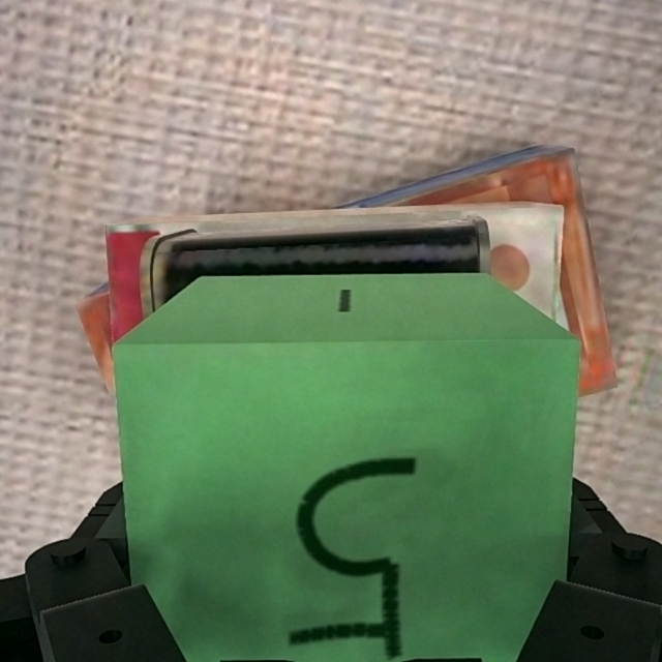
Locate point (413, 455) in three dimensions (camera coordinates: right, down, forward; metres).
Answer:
(0.012, 0.019, 0.110)

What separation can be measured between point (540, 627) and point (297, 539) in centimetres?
4.4

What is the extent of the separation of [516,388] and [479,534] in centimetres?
2.4

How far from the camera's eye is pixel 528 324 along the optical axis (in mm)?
116

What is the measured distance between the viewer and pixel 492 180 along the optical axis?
0.896ft

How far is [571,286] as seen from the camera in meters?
0.281

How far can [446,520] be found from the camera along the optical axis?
11.3 centimetres

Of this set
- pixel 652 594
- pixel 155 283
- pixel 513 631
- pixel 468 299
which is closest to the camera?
pixel 652 594

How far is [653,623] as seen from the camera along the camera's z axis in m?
0.081

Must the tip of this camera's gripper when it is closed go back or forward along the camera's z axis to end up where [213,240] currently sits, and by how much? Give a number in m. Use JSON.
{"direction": "forward", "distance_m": 0.039}

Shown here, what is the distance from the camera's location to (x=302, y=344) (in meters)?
0.107

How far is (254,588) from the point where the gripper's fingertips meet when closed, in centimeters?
4.0

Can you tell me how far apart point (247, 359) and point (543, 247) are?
0.491 ft

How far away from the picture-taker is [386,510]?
4.42 inches

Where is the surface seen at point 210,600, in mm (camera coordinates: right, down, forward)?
(-19, 43, 116)

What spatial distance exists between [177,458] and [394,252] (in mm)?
92

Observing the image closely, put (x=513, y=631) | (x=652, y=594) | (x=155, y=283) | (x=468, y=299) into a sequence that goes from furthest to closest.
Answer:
(x=155, y=283) → (x=468, y=299) → (x=513, y=631) → (x=652, y=594)

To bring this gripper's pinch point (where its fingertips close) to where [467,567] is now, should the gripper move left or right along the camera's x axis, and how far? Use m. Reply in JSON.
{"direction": "right", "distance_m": 0.018}

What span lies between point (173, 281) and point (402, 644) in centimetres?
10.6

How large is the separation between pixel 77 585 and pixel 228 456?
0.027 metres

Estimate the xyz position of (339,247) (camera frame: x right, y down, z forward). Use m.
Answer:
(0.002, -0.021, 0.186)

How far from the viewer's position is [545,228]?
229 mm

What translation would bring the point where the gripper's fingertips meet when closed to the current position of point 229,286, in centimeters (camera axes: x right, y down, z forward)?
(-2.5, -4.5, 0.7)

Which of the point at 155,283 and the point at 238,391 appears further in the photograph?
the point at 155,283

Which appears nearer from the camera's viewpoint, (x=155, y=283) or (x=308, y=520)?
(x=308, y=520)

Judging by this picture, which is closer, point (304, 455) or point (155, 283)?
point (304, 455)

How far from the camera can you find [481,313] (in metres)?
0.125
